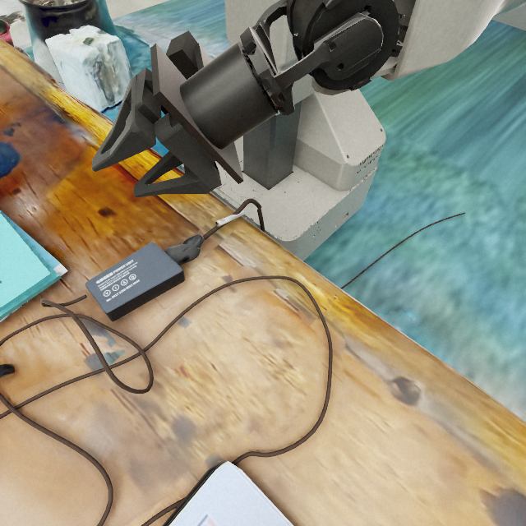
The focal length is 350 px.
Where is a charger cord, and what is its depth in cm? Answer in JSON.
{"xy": [293, 445], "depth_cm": 31.7}
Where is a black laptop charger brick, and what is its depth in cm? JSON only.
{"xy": [151, 267], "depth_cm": 38.7}
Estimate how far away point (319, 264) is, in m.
1.260
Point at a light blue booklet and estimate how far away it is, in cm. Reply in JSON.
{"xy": [35, 246], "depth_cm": 41.8}
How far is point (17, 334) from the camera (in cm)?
37.4
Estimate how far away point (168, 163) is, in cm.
33.2
